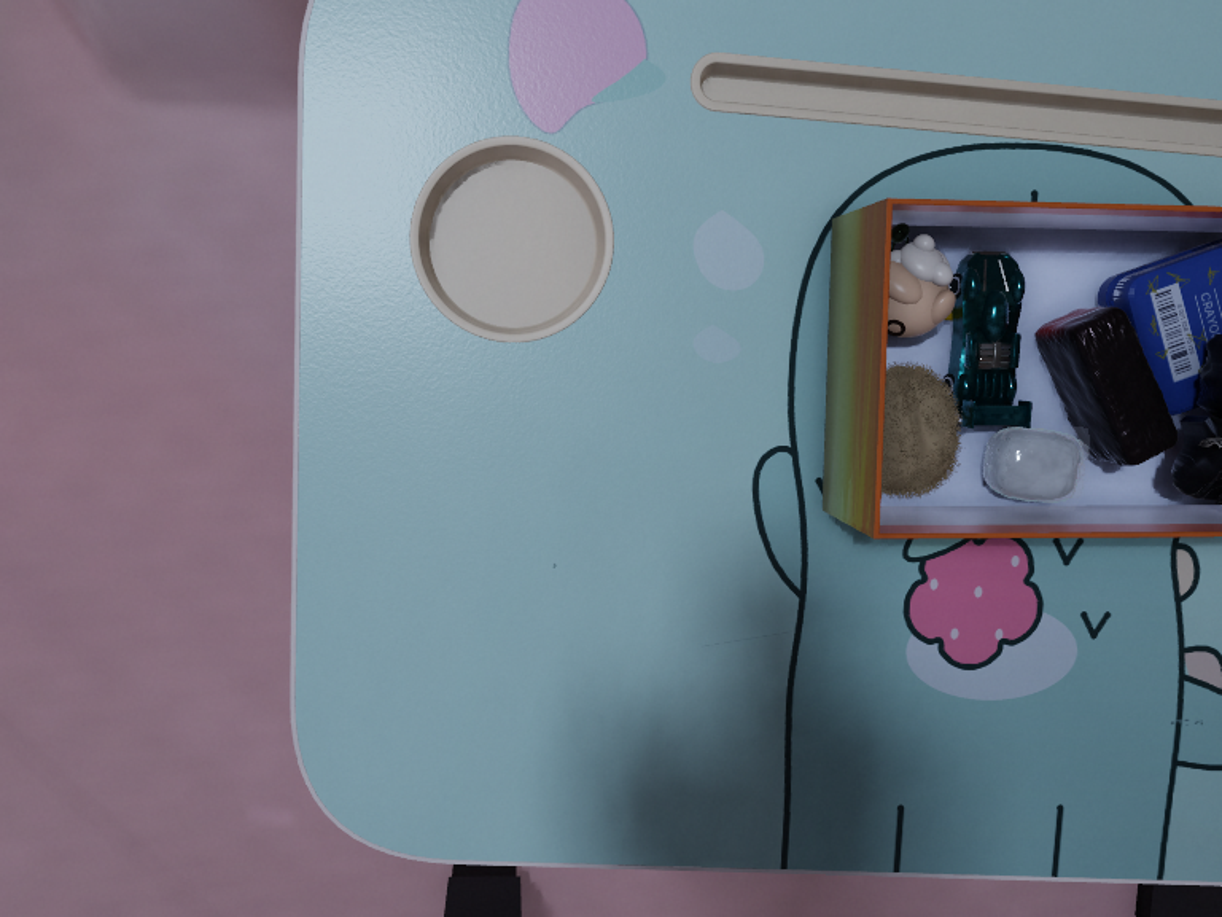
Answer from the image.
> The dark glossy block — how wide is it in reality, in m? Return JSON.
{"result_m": 0.041}
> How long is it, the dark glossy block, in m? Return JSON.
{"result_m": 0.069}
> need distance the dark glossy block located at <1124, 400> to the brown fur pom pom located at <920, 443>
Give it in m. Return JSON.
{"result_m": 0.088}
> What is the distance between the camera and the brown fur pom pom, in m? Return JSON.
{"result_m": 0.417}
